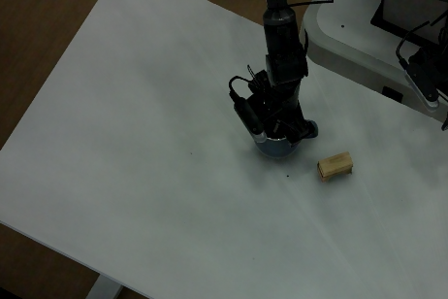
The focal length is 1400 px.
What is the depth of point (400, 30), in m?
3.193
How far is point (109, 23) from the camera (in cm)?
281.2
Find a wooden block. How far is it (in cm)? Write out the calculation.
Location: (334, 167)
Edge pixels: (320, 169), (350, 158)
Span in pixels = sqrt((350 - 320)**2 + (169 - 158)**2) = 32 px
Physical span ~ 6.2 cm
Distance = focal length * physical span / span in pixels = 1400 * 6.2 / 32 = 271.2 cm
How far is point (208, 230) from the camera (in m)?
2.654
